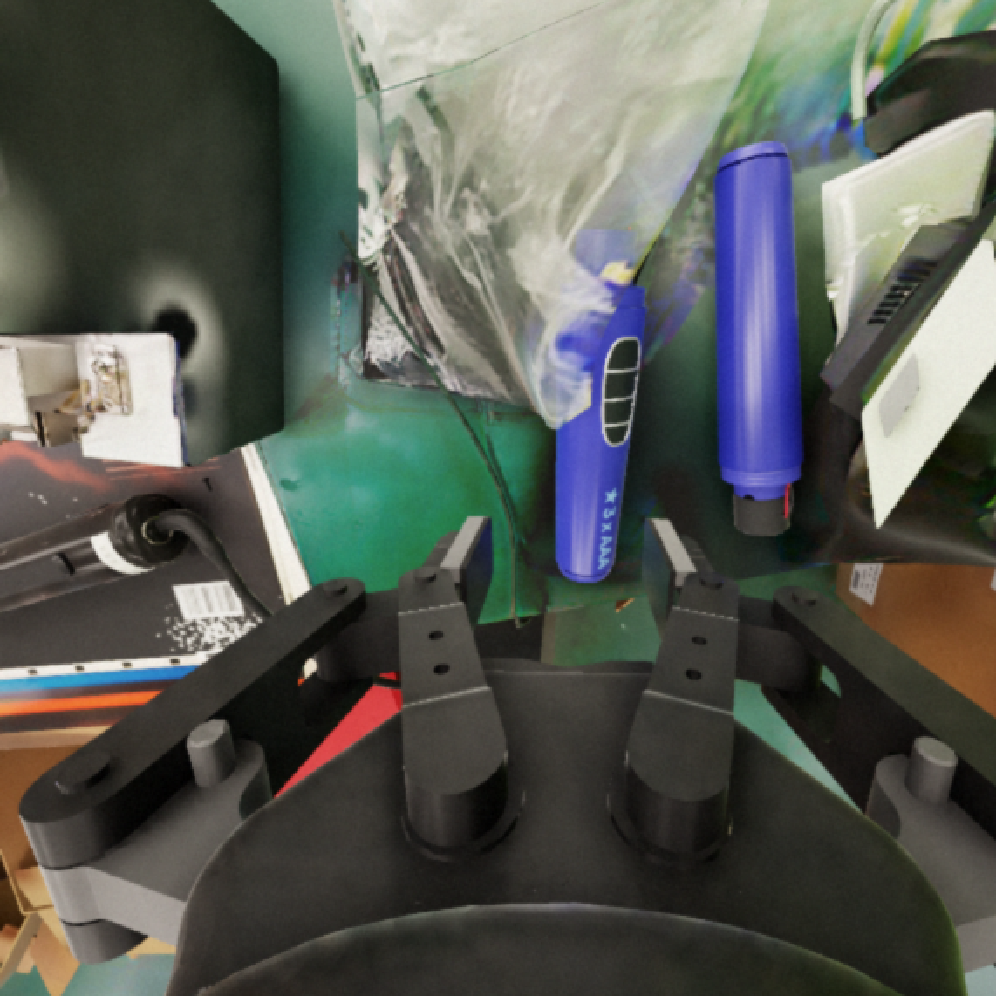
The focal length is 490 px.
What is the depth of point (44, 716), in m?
0.332
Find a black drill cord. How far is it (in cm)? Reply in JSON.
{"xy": [199, 527], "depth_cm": 26.1}
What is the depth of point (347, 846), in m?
0.056
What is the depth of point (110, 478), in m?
0.284
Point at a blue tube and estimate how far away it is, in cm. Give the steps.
Position in the image: (754, 400)
Endpoints: (749, 144), (762, 498)
Size in pixels = √((762 − 749)² + (498 − 144)²) = 354 px
Physical size ≈ 15.6 cm
Depth = focal length × physical size / size in pixels = 490 × 15.6 / 354 = 21.6 cm
